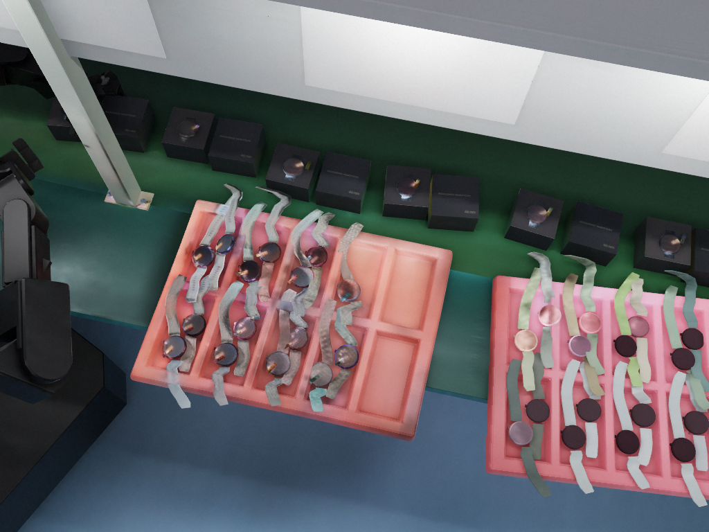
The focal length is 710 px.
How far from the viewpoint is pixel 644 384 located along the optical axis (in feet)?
4.337

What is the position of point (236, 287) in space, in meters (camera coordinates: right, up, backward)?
(-0.228, -0.041, -1.368)

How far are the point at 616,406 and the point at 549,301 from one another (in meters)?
0.228

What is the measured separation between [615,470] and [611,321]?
285 millimetres

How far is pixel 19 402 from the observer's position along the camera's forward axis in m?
1.733

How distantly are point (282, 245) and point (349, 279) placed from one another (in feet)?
0.507

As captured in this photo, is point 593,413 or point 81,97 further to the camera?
point 593,413

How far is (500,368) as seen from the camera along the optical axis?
52.20 inches

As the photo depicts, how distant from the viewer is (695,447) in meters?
1.289

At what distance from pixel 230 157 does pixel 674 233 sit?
0.903 m

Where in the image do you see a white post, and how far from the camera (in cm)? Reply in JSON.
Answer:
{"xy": [124, 188], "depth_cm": 138.7}

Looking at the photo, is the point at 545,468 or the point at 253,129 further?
the point at 253,129

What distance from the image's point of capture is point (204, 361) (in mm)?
1317

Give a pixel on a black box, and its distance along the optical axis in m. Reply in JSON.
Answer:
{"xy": [585, 239], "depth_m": 1.400}

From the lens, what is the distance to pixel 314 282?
1.389 meters

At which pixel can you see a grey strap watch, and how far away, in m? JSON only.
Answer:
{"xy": [304, 276], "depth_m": 1.393}

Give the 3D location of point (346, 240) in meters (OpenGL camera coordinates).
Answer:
(-0.016, 0.052, -1.412)

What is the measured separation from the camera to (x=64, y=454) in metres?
1.785

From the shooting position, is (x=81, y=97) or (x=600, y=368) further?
(x=600, y=368)

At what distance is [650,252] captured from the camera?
139.6cm
